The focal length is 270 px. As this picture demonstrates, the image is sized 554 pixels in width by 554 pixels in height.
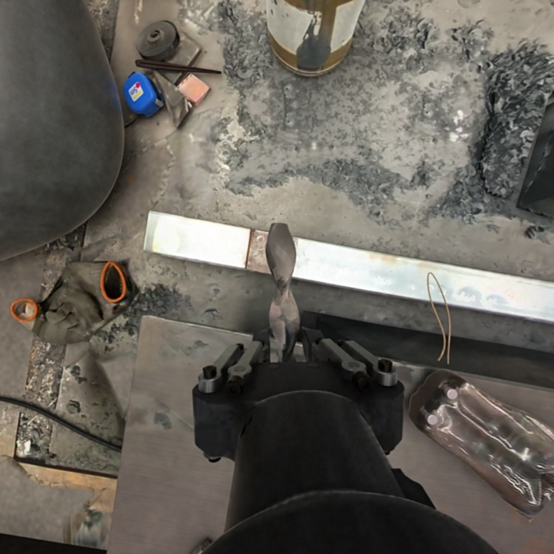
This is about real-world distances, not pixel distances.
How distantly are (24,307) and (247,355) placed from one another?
1.968ft

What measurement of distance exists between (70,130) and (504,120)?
701 millimetres

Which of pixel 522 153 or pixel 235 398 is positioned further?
pixel 522 153

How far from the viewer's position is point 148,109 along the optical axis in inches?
19.66

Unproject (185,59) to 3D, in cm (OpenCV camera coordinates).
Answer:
(-16.9, -40.4, 50.5)

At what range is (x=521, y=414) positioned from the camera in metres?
0.259

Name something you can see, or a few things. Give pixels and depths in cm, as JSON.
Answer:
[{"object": "grey gloves", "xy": [80, 300], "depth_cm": 50.9}, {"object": "blue tape measure", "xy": [149, 97], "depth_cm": 48.2}]

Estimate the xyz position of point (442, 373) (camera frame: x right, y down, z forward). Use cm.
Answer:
(16.5, 9.7, 27.1)

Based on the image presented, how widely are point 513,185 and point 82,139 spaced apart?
0.715 m

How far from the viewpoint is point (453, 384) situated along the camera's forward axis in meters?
0.256

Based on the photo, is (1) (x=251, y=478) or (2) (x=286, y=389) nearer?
(1) (x=251, y=478)

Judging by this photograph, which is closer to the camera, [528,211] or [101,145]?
[101,145]

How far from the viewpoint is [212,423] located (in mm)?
107

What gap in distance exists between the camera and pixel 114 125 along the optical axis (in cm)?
43.6

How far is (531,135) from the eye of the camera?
48.7 centimetres

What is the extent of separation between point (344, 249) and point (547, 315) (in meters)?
0.373

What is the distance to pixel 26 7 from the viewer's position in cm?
30.7

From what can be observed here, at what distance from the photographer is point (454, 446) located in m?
0.254
